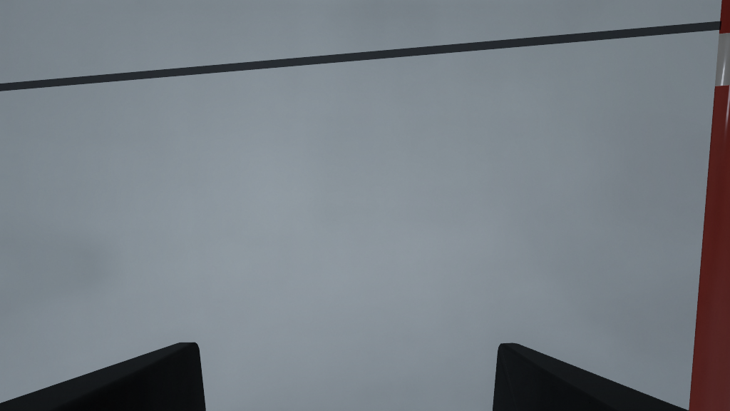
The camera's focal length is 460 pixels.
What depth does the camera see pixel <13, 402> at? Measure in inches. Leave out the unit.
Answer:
1.6
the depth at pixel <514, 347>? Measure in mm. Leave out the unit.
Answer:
66
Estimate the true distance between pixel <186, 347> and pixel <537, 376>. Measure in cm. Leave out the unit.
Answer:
4.7
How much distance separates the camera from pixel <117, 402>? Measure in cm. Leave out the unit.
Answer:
4.8
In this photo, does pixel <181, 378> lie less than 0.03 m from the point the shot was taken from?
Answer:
Nope.
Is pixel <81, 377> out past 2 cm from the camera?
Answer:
Yep.
